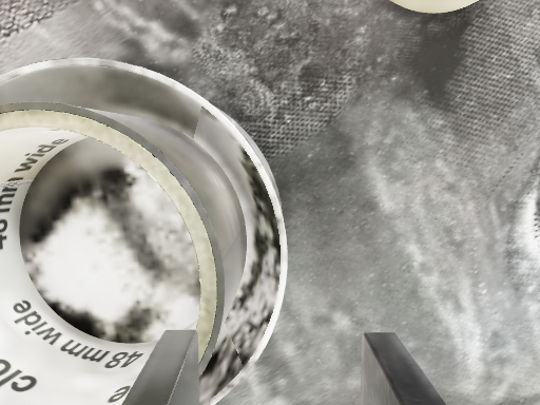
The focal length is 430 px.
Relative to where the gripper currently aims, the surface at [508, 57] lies 99 millimetres to the right and 89 millimetres up.
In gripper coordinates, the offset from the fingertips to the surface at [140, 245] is 49 millimetres to the left, 15 millimetres up and 63 millimetres forward.
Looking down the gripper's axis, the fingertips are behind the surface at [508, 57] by 97 millimetres.
